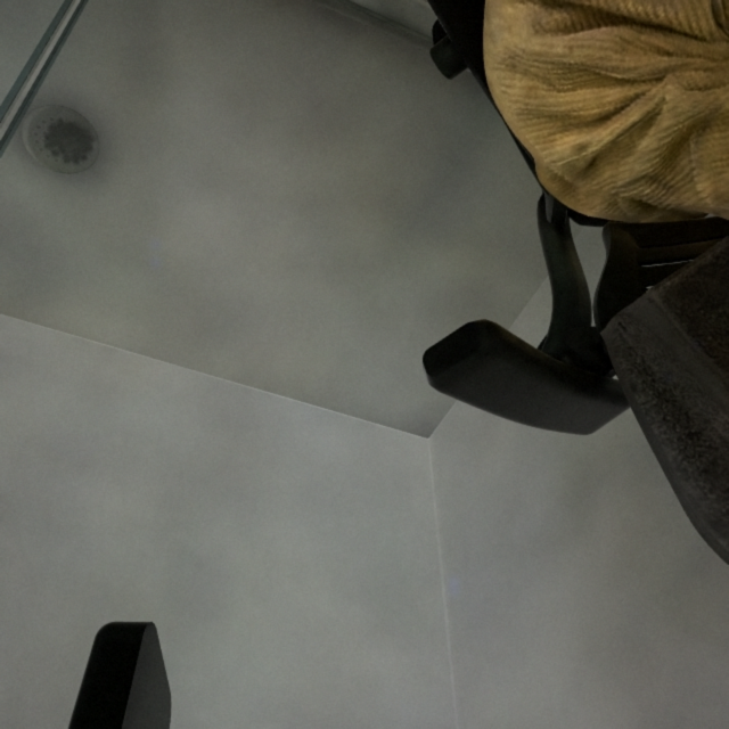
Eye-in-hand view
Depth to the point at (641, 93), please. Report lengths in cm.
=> 60.5 cm.
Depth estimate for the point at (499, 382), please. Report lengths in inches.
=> 19.3 in.
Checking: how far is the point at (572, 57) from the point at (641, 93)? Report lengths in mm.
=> 56 mm.
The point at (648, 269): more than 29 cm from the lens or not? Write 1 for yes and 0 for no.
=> 1
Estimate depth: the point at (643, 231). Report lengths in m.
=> 0.673 m.
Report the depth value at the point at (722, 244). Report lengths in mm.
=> 575 mm.
